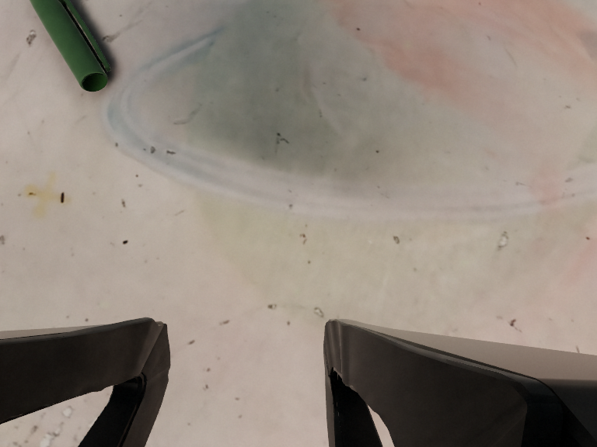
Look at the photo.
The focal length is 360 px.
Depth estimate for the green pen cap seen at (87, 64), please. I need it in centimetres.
17 cm
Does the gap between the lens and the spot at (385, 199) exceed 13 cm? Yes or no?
yes
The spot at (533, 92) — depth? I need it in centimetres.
17 cm
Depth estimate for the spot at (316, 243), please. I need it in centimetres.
17 cm
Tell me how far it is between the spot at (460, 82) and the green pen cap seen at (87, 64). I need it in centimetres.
18 cm
